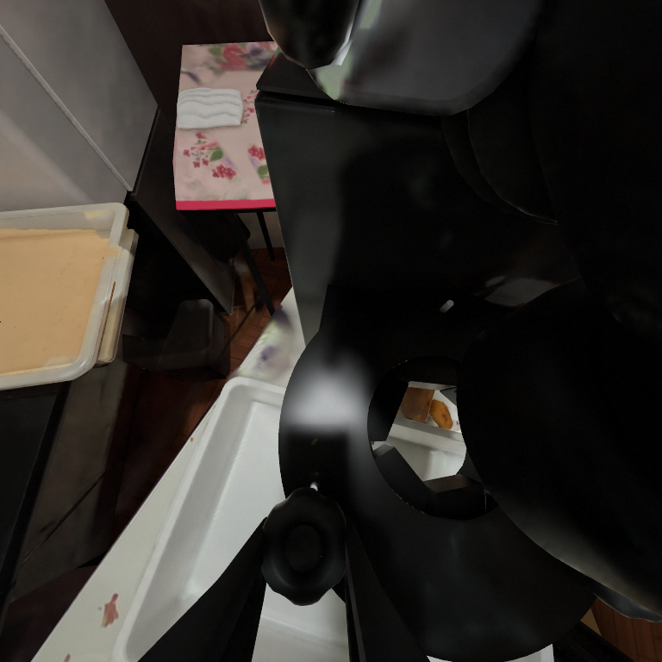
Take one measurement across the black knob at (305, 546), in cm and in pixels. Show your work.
Physical size ≈ 3.1 cm
Opposite edges: (263, 546), (344, 546)
Size in pixels = 344 - 263 = 81 px
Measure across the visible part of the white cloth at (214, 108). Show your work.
Physical size ≈ 15.9 cm
Opposite edges: (176, 108), (243, 108)
Size in pixels = 243 - 176 = 67 px
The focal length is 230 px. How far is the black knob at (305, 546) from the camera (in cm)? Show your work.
Distance = focal length * physical size / size in pixels = 230 * 3.1 / 81 = 8.8 cm
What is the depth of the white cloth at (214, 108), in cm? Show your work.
Distance = focal length * physical size / size in pixels = 230 * 15.9 / 67 = 54.6 cm
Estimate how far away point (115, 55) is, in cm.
61.1
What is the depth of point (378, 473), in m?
0.136
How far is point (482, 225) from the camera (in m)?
0.141
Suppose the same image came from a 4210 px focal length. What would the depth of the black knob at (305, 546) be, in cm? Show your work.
Distance = focal length * physical size / size in pixels = 4210 * 3.1 / 81 = 161.1 cm
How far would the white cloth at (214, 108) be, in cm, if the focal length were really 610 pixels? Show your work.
Distance = focal length * physical size / size in pixels = 610 * 15.9 / 67 = 144.8 cm
